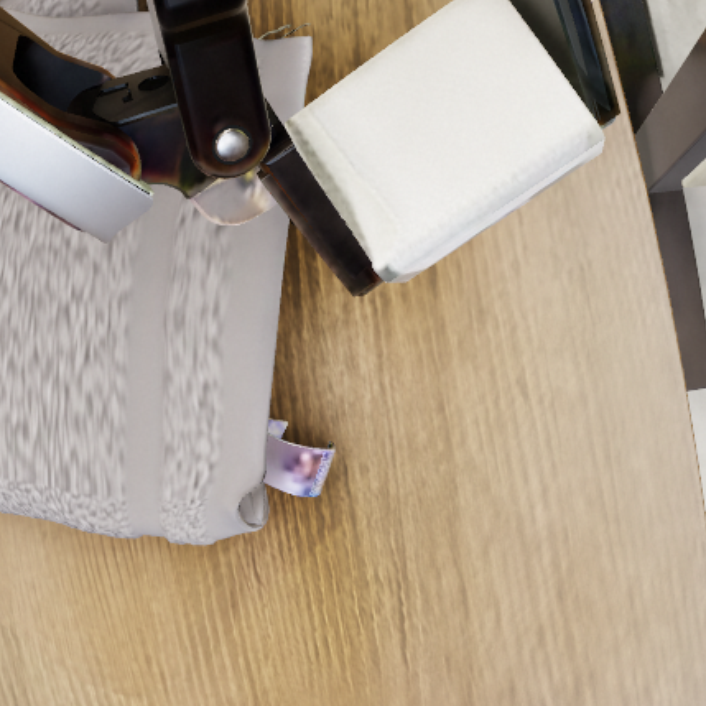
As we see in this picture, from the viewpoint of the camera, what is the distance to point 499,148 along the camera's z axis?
0.119 metres

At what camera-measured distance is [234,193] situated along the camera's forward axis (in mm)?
110

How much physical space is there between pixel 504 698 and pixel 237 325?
0.145 meters

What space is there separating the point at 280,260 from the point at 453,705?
15.2 cm

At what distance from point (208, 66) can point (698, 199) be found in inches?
36.44

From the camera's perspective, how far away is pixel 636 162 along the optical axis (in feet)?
0.692

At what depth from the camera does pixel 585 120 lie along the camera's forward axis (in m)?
0.114

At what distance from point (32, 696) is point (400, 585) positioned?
154 millimetres

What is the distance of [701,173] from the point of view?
36.4 cm

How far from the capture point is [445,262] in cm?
22.1

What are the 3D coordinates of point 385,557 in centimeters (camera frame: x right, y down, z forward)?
(0.9, 6.5, 22.3)

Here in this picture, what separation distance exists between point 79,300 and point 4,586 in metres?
0.120

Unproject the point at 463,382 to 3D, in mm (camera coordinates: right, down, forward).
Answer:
(33, 9, 220)

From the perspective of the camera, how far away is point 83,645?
24.1 cm

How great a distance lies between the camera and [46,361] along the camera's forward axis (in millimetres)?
219

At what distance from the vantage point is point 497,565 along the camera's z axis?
218 millimetres

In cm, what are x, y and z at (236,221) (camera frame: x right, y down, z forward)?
(-1.9, -2.1, 11.4)
